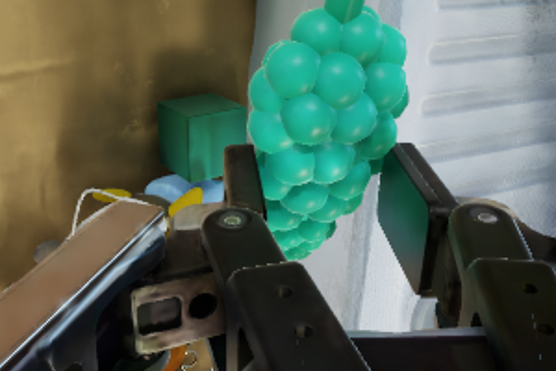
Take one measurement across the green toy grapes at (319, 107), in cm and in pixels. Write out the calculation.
True span ≈ 3.7 cm
Edge pixels: (256, 71), (390, 148)
Span in pixels = √((390 − 256)² + (148 − 71)²) = 155 px
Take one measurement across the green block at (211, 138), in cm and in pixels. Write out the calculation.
True span ≈ 3.9 cm
Edge pixels: (159, 138), (246, 138)
Span in pixels = 246 − 159 = 87 px
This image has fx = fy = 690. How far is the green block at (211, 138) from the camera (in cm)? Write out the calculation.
Distance = focal length × true span ÷ span in pixels = 690 × 3.9 ÷ 87 = 30.9 cm
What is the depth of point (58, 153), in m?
0.283
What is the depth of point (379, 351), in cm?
9.7
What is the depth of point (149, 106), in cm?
30.4
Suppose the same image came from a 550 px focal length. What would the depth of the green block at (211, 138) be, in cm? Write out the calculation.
Distance = focal length × true span ÷ span in pixels = 550 × 3.9 ÷ 87 = 24.7 cm
